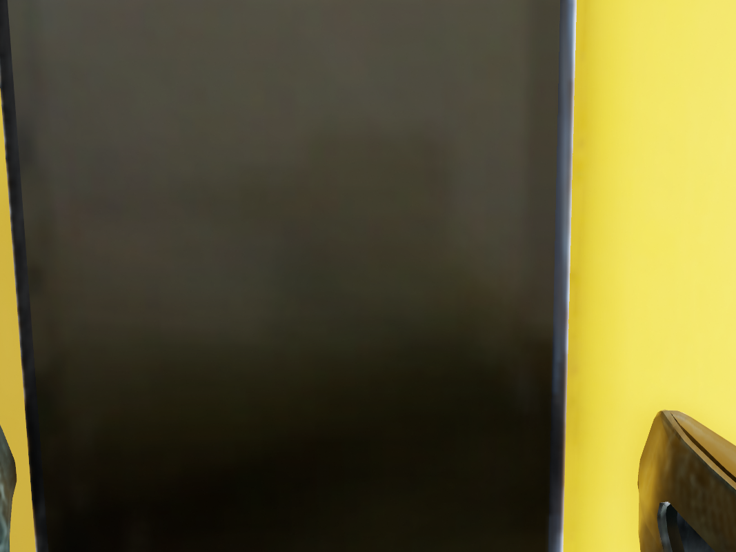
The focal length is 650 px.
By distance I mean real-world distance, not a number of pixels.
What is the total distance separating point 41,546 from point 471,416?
0.219 ft

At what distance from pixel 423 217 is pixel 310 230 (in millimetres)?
16

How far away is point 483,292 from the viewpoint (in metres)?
0.09

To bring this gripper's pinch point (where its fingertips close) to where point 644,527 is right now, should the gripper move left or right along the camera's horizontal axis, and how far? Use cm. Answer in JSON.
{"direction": "right", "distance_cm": 4.5}

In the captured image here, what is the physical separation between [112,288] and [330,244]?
31mm

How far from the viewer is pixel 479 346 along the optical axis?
93mm

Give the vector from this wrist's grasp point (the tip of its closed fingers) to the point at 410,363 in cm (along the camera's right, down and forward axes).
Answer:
(1.3, -1.2, 0.0)

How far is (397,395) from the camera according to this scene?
94 millimetres

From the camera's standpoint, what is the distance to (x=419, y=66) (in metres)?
0.09

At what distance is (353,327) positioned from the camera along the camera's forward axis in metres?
0.09

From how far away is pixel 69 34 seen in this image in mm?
87

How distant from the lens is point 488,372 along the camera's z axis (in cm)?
9.4

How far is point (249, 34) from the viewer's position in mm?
88

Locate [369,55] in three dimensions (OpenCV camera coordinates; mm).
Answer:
(0, -30, 88)

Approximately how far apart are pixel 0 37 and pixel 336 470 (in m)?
0.08

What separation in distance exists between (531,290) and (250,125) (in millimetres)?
45

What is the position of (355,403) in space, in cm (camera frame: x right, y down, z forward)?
(-0.2, 1.8, 9.4)

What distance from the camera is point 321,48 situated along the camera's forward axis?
0.09m

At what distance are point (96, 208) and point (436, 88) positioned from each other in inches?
1.96

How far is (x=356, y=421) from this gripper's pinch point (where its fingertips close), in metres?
0.006

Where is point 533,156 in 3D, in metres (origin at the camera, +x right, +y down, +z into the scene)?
(0.023, -0.016, 0.090)
